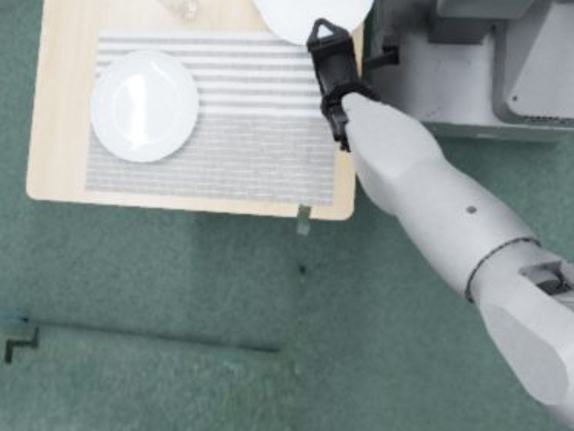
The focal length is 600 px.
Q1. quick check: the surface at [50, 74] or the surface at [488, 248] closer to cam?
A1. the surface at [488, 248]

Q2. Now find how far the white plate near [142, 94] is from the surface at [183, 50]. Roughly is fine. Spell it out.
A2. four inches

Q3. Give me the depth of the surface at [183, 50]. Roughly is fine. Spell it out.
A3. forty-two inches

Q4. i need the depth for the white plate near [142, 94]
Roughly is fine. Spell it out.
A4. forty-two inches

Q5. the depth at the surface at [219, 168]? Roughly is fine. Spell it out.
A5. forty-one inches

Q6. How far off is the surface at [233, 56] from whoever took this picture? Roughly is fine. Spell it out.
A6. forty-one inches

Q7. Roughly how far is the surface at [213, 51] from the surface at [50, 74] in the actual scene? Roughly is fine. Spell it out.
A7. twelve inches

Q8. Give the 3D distance separating the surface at [360, 19] and the surface at [233, 56]. Roughly is fine. Spell it out.
A8. nine inches

